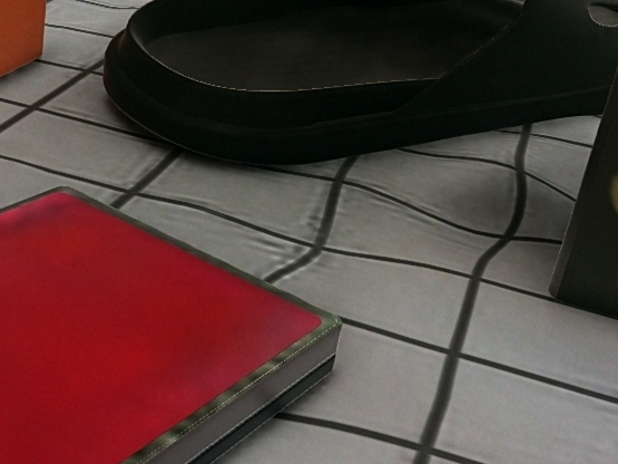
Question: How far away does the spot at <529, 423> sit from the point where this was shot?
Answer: 237 millimetres

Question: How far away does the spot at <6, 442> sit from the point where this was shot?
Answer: 184 millimetres

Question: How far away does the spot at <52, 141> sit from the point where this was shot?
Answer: 321 millimetres

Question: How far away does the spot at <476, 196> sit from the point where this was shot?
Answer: 333 millimetres

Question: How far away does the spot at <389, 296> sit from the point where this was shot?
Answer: 272 millimetres

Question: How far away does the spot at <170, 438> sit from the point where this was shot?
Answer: 192 millimetres

